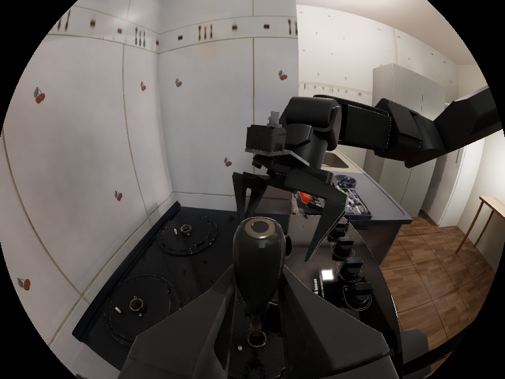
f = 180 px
1. how far is the black stove knob at (355,294) away from the gripper tips
[centimeters]
about 25.6cm
